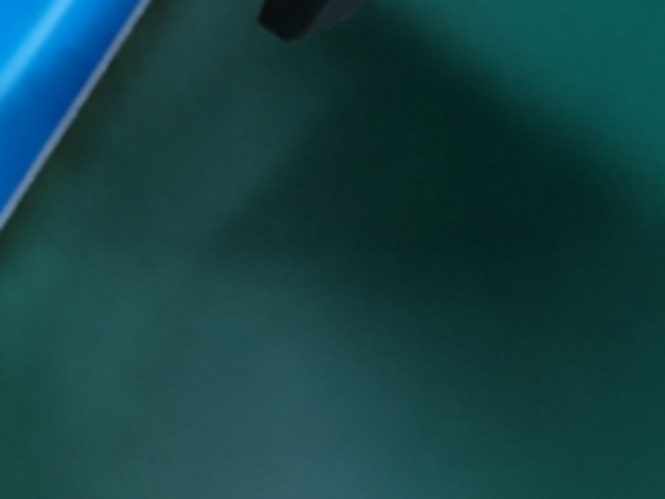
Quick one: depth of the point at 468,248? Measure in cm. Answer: Roughly 21.0 cm
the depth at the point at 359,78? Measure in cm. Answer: Roughly 21.5 cm
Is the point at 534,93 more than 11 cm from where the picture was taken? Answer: Yes
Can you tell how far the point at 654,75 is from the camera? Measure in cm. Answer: Roughly 21.8 cm
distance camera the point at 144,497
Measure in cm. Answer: Roughly 19.8 cm
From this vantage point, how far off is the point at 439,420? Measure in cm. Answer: Roughly 20.3 cm
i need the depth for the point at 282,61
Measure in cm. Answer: Roughly 21.5 cm
